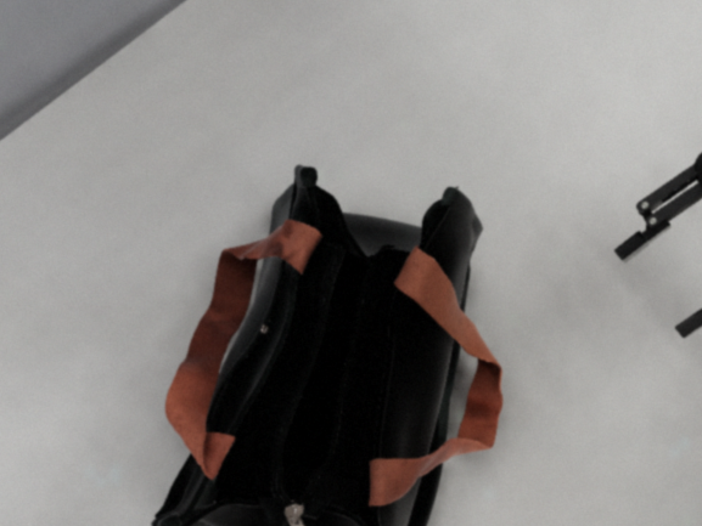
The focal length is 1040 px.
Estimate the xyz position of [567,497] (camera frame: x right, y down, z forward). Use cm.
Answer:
(15.4, 16.7, 73.5)

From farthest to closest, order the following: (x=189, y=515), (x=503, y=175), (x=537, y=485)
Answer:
(x=503, y=175) > (x=537, y=485) > (x=189, y=515)

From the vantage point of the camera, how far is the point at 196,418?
0.561 m

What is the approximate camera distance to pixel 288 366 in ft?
1.884

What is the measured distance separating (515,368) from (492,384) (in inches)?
2.93

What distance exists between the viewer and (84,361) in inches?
29.63

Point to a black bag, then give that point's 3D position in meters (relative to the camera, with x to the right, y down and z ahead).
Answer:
(359, 320), at (0.005, 0.032, 0.576)

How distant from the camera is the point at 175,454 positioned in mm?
738

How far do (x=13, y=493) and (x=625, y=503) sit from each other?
43.8 centimetres

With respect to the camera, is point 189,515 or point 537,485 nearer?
point 189,515

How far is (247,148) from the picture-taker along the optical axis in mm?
791

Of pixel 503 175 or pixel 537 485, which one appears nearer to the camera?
pixel 537 485

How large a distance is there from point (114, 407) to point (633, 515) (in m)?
0.380

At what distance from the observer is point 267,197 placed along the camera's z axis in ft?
2.567

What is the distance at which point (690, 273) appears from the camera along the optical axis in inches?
30.45

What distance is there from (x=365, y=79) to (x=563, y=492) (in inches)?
13.47

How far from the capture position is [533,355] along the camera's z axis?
2.487 feet

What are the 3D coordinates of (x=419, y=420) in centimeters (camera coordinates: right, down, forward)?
(4.0, 9.3, 61.0)
